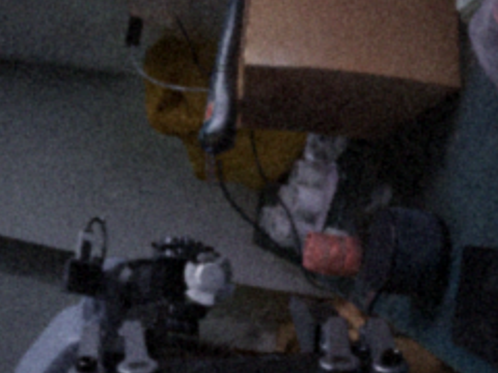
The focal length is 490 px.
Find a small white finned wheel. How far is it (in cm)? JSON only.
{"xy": [212, 291], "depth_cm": 37.3}
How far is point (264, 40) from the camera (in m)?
0.38
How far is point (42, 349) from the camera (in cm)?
62.9
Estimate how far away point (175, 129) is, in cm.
97.8
